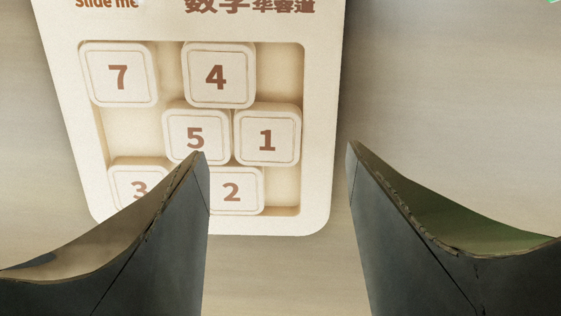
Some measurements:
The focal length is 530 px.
What's the horizontal offset of the beige block seen at (x=206, y=67) from the tool tip in this view?
Answer:
2.4 cm to the left
what's the side-to-side gap from the fingers to the surface at (x=290, y=178)
Answer:
0.8 cm to the right
Forward gap along the gripper's axis between gripper tips and the beige block seen at (x=206, y=67)?
Answer:
5.8 cm
